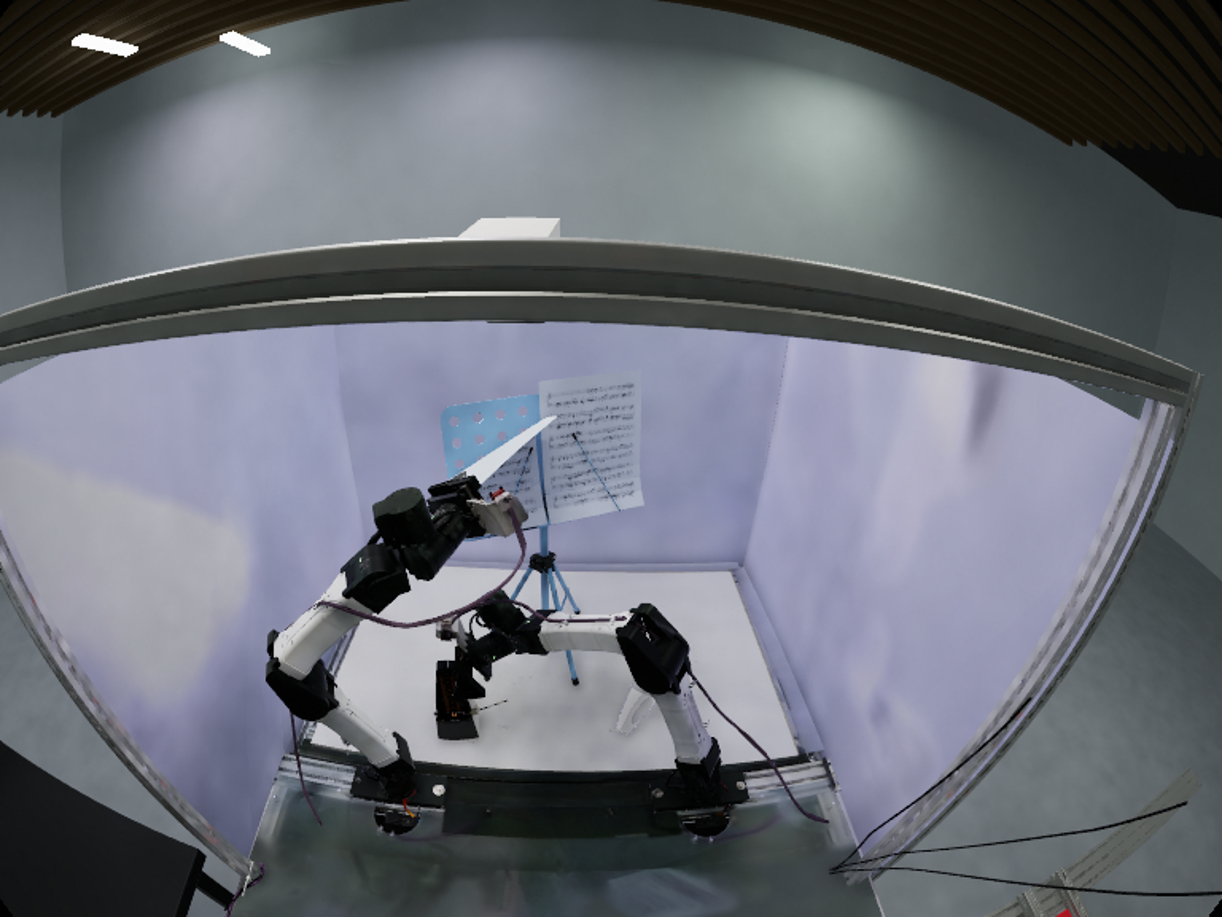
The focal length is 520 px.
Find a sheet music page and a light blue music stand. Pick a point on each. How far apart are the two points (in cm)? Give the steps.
Sheet music page: pixel (600, 424), depth ~ 102.4 cm
Light blue music stand: pixel (467, 409), depth ~ 90.6 cm
Gap across the image ~ 23.9 cm
Depth gap = 102.4 - 90.6 = 11.8 cm
Distance = sqrt(gap across the image**2 + depth gap**2) = sqrt(23.9**2 + 11.8**2) = 26.7 cm
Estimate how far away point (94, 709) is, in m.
0.357
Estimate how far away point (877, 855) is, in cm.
62.5
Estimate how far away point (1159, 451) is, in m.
0.297
